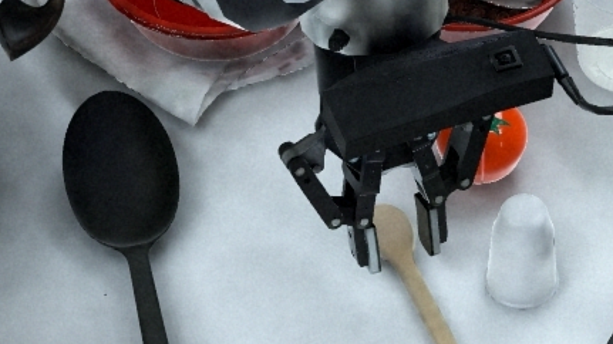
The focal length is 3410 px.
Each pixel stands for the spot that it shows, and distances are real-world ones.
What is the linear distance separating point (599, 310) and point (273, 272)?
0.670 feet

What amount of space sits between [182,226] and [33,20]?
6.32 inches

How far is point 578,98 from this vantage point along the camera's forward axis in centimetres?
193.3

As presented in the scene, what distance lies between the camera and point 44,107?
221.9cm

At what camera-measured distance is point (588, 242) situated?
213.4 centimetres

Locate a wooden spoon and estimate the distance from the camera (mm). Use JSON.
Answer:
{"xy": [391, 240], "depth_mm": 2136}

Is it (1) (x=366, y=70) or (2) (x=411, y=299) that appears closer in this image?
(1) (x=366, y=70)

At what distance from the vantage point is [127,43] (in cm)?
224.2

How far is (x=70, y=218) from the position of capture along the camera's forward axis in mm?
2158

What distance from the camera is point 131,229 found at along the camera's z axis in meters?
2.150

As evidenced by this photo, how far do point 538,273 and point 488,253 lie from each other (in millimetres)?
58

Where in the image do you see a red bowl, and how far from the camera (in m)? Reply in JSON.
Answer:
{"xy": [179, 47], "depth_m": 2.204}

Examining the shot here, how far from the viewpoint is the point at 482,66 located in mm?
1934

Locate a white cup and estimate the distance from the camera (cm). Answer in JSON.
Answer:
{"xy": [512, 276], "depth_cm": 208.1}

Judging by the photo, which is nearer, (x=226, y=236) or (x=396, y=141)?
(x=396, y=141)

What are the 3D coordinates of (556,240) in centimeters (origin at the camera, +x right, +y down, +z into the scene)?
(15.7, 4.3, 213.5)

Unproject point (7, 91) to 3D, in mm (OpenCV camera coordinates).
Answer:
(-195, -52, 2228)

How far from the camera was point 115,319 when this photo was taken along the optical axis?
210.6 cm

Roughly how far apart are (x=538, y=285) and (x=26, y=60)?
389 millimetres

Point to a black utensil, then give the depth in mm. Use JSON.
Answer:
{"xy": [104, 159], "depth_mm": 2167}
